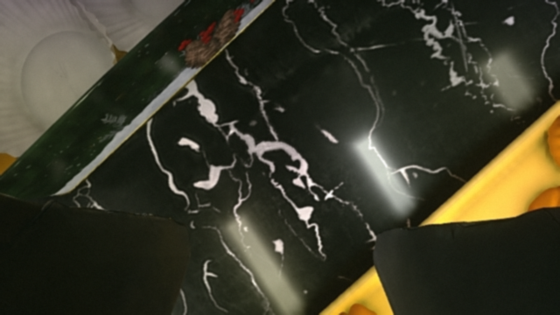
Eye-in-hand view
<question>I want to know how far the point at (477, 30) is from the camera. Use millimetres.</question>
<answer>174</answer>
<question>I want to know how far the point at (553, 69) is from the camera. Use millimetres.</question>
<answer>171</answer>
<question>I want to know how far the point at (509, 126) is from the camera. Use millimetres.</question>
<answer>173</answer>
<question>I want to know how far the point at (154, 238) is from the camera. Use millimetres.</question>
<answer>83</answer>
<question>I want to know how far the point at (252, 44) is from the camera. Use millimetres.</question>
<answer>181</answer>
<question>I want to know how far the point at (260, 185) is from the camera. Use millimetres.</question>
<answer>182</answer>
